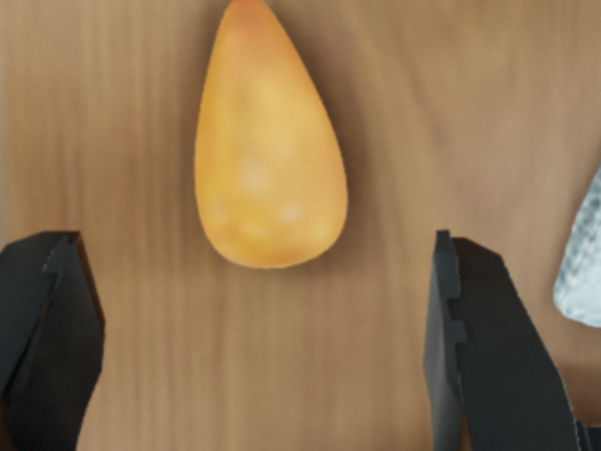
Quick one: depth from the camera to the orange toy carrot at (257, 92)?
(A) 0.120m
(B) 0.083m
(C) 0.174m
(C)

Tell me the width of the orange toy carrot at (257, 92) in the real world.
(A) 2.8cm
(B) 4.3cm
(A)

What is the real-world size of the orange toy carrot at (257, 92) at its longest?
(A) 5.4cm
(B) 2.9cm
(A)

